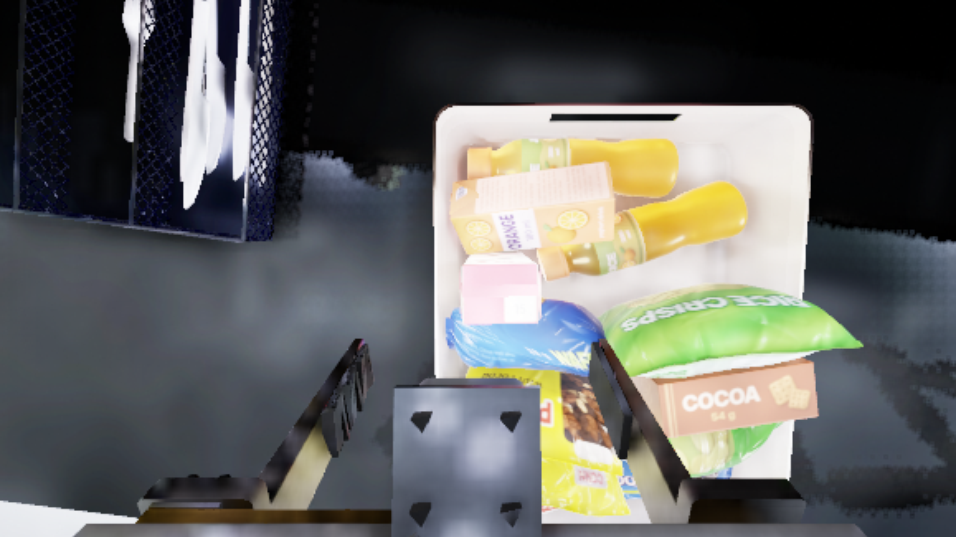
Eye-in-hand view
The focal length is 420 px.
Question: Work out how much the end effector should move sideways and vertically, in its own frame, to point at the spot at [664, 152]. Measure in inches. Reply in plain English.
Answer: Go 5.4 in right and 2.9 in up.

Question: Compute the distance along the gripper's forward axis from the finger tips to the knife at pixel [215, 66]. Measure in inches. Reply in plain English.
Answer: About 9.2 in, forward only.

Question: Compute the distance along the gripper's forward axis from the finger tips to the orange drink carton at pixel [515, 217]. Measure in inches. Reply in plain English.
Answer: About 5.4 in, forward only.

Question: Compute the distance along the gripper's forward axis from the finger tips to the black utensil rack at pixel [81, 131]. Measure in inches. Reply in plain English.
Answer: About 8.7 in, forward only.

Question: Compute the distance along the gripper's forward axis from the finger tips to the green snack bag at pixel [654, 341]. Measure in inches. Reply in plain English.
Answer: About 2.3 in, forward only.

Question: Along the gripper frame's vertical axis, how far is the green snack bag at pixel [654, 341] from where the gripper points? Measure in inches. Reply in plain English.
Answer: Go 1.0 in down.

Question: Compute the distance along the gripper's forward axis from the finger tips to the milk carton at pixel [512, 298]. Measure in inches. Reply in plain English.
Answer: About 2.8 in, forward only.

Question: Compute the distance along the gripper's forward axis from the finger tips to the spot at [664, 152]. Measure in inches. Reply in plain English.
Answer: About 6.6 in, forward only.

